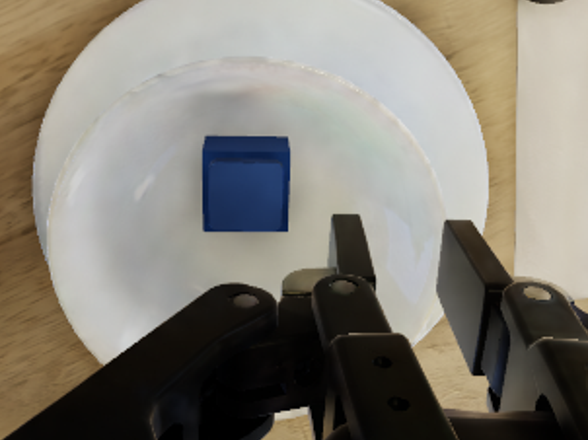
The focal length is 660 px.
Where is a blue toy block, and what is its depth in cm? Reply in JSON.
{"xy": [254, 174], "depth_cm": 23.6}
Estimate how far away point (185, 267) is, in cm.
27.2
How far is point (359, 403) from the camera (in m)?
0.085
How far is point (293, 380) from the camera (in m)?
0.118
